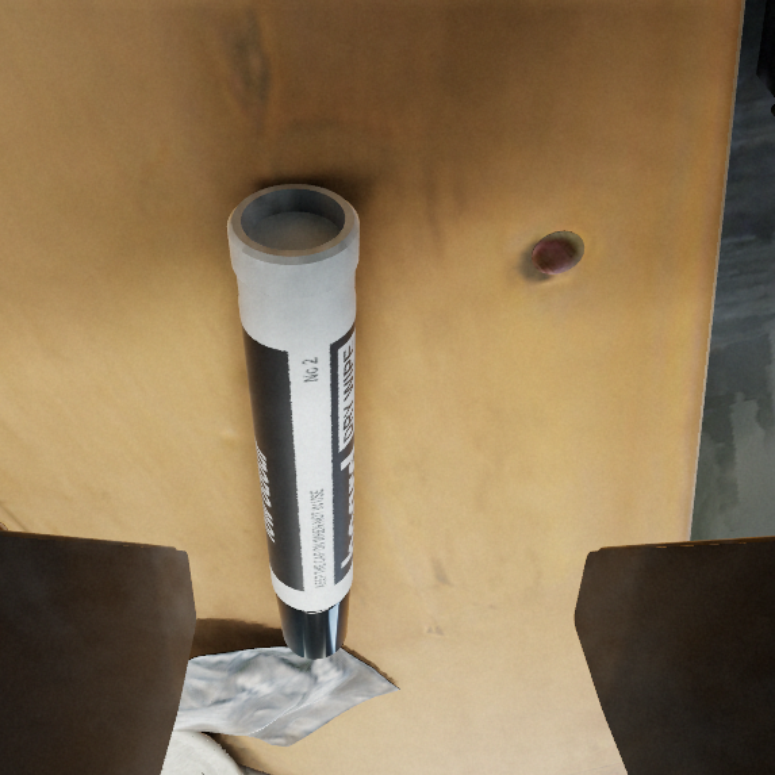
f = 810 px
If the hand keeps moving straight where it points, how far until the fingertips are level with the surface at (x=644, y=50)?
Approx. 41 mm.
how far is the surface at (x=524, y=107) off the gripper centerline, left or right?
19 mm right.
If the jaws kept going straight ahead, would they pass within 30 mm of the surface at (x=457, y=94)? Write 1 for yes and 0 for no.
0
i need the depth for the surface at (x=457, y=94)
Approx. 107 mm.
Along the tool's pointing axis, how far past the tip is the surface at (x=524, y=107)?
Approx. 43 mm.
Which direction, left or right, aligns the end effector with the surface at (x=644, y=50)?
Right.
